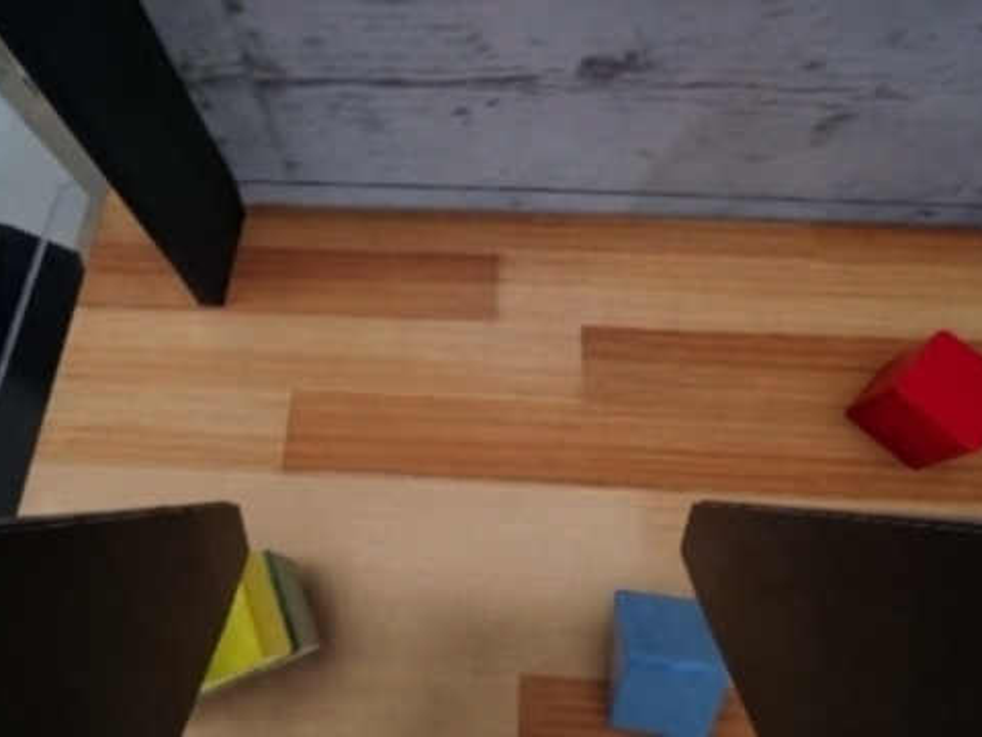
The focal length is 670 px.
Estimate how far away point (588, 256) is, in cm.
25.7
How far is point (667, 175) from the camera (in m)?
0.237
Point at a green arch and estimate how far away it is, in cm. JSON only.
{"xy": [297, 623], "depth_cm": 19.1}
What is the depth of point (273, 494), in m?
0.228
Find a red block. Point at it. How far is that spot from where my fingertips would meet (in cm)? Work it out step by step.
Where the fingertips would meet: pixel (465, 524), depth ≈ 11.1 cm
Red block: pixel (915, 424), depth ≈ 20.9 cm
Ahead = object depth − fingertip depth = 20.9 − 11.1 = 9.8 cm
Right of the fingertips ≈ 14.3 cm
Down from the fingertips ≈ -0.8 cm
Straight-line distance = √(ahead² + right² + down²) = √(9.8² + 14.3² + (-0.8)²) = 17.4 cm
